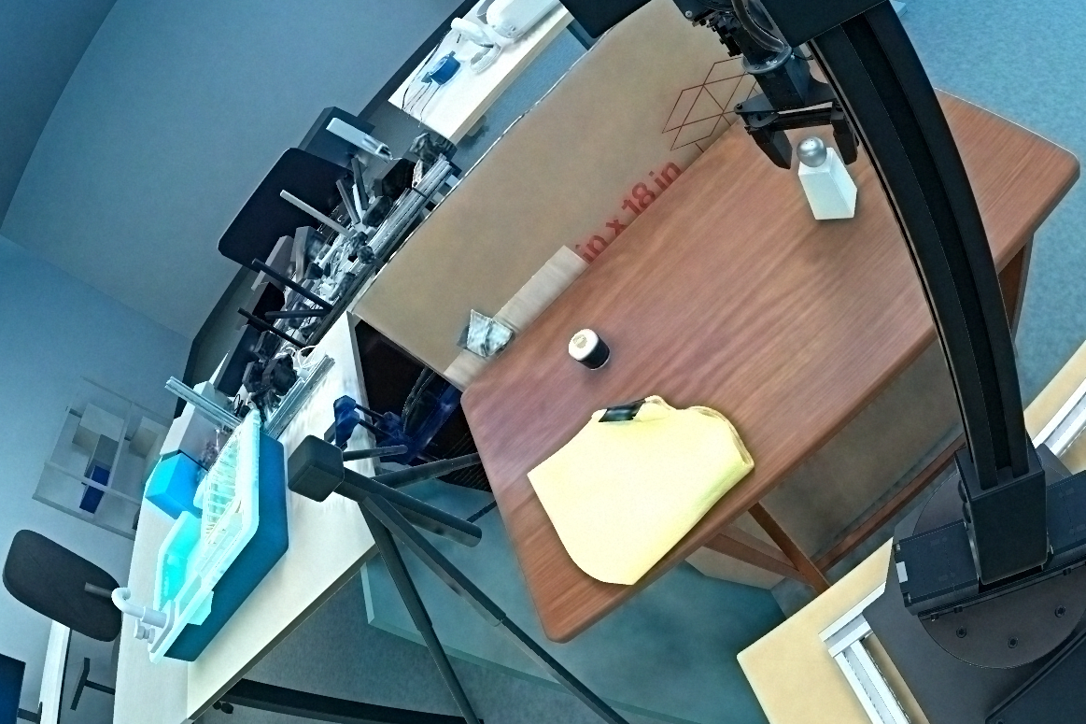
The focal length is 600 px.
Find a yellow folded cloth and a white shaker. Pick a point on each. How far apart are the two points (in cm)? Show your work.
Yellow folded cloth: at (661, 485), depth ~ 43.2 cm
White shaker: at (837, 189), depth ~ 39.3 cm
Offset across the image ~ 27.6 cm
Depth offset = 43.2 - 39.3 = 3.9 cm
Total distance = sqrt(offset across the image**2 + depth offset**2) = sqrt(27.6**2 + 3.9**2) = 27.9 cm
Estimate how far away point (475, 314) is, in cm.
65.8
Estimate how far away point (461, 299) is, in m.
0.652
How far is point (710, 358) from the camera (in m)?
0.470
